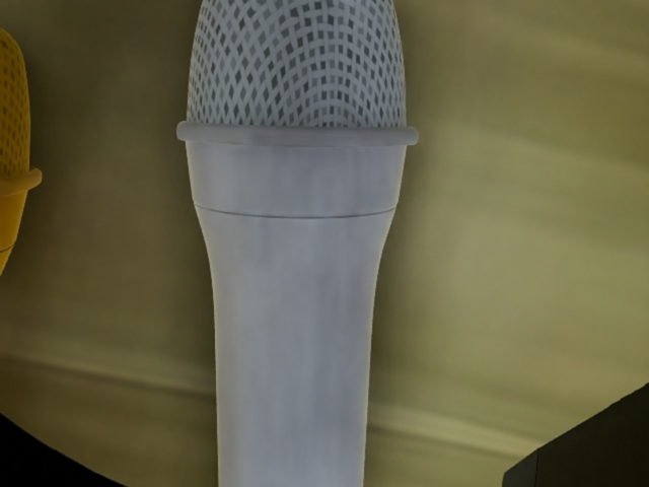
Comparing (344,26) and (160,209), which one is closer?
(344,26)

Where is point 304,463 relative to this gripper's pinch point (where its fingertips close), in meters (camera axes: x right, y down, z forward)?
(0.000, 0.013, 0.039)

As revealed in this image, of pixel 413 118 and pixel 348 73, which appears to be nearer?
pixel 348 73

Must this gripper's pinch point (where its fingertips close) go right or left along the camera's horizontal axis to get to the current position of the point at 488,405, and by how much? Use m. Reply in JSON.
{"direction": "right", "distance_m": 0.047}

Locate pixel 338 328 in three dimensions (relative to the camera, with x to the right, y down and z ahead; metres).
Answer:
(0.003, 0.017, 0.141)

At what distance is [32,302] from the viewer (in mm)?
176

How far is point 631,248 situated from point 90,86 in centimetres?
14.2

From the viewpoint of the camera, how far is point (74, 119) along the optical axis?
0.559 feet

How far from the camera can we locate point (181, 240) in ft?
0.58

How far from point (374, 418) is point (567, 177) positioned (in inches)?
3.14

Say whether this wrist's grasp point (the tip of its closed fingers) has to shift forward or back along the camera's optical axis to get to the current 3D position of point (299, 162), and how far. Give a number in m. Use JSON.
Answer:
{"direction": "forward", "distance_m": 0.021}

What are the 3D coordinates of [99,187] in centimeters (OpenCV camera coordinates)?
(-5.6, -1.4, 17.3)

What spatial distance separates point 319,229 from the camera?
0.13 m

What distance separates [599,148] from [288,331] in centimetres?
9.5

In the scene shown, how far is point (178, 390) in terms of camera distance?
181 millimetres

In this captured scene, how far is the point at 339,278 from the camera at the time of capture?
0.452ft

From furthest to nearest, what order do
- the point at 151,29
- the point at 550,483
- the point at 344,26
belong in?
the point at 151,29, the point at 344,26, the point at 550,483

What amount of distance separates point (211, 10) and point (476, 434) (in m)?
0.12

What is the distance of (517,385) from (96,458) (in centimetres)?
11.2

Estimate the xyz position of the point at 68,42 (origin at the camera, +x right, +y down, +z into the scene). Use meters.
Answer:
(-0.061, -0.048, 0.168)

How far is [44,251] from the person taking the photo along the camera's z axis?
0.573ft

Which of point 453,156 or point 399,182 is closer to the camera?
point 399,182

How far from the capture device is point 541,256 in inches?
7.08

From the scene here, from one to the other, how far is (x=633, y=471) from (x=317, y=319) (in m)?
0.08

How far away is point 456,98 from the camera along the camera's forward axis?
0.569ft

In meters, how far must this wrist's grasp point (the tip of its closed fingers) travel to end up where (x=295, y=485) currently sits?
0.04

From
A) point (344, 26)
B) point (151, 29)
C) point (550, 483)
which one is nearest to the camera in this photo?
point (550, 483)
